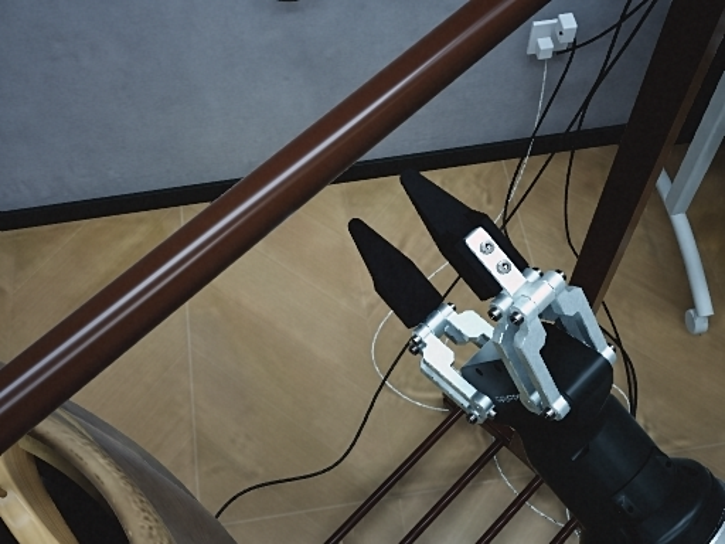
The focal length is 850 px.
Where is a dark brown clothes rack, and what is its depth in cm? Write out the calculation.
Position in the image: (435, 68)
Opposite edges: (237, 182), (275, 227)
Apparent size = √((275 - 237)² + (227 - 182)²) = 59 px
Physical size ≈ 2.4 cm
Depth = focal length × physical size / apparent size = 850 × 2.4 / 59 = 34.6 cm
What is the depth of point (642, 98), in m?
0.753
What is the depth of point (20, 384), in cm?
30.9
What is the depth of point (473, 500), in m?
1.699
